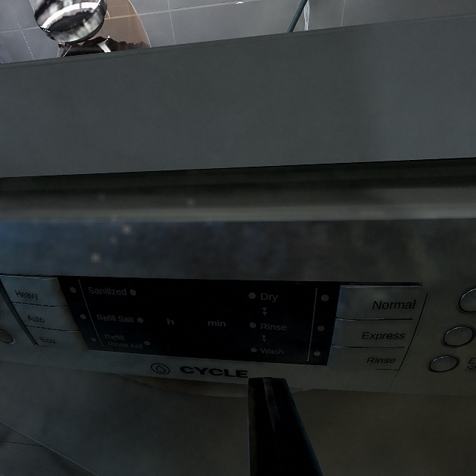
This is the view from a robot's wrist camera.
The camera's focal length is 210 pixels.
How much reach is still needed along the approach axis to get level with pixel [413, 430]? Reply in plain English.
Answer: Measured along the approach axis, the fingertips are short of pixel [413, 430] by 9.7 cm.
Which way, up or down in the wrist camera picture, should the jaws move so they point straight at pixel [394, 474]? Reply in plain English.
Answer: In the camera picture, the jaws need to travel toward pixel [394, 474] by going down.
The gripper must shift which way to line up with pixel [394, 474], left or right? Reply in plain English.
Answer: Pixel [394, 474] is positioned to the gripper's right.
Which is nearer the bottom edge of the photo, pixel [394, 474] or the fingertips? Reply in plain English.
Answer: Pixel [394, 474] is nearer the bottom of the photo than the fingertips.
